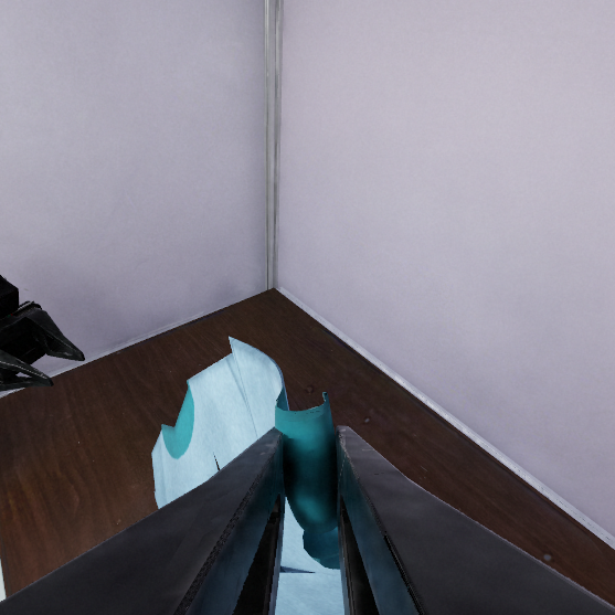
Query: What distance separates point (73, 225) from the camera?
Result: 64.3 cm
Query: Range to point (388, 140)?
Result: 59.9 cm
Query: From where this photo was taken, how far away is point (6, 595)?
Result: 40.7 cm
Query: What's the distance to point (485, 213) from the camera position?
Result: 51.3 cm
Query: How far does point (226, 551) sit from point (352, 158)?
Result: 72.8 cm
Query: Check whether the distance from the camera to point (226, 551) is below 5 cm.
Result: yes
